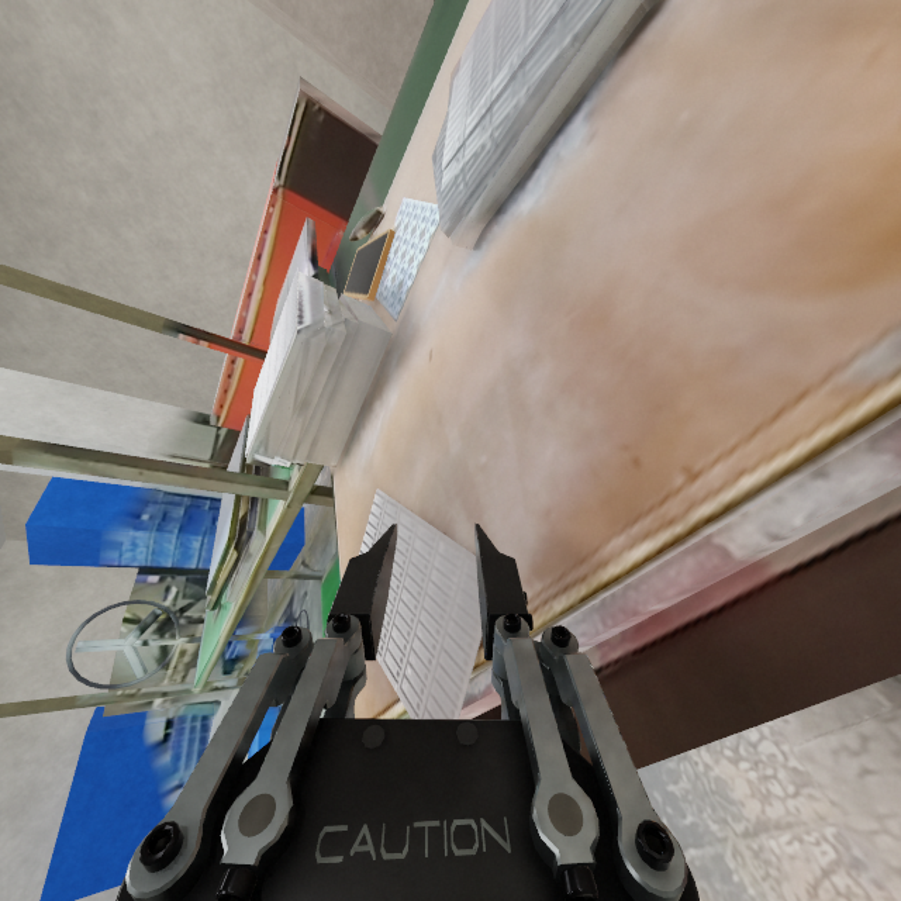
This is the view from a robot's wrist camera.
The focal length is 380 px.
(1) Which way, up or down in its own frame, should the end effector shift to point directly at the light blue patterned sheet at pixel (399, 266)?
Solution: Up.
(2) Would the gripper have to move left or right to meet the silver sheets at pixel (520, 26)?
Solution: Right.
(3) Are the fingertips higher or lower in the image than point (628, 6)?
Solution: Lower.
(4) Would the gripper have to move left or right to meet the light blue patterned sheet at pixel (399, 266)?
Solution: Left.
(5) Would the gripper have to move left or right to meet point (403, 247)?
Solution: Left.
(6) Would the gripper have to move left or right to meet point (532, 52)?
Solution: Right.
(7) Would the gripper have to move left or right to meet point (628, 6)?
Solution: Right.
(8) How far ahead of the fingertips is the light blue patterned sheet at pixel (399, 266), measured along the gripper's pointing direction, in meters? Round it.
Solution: 0.36 m.
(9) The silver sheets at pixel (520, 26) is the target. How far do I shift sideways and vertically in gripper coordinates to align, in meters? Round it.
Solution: Right 0.06 m, up 0.27 m.
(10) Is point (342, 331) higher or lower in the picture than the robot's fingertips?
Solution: Higher.
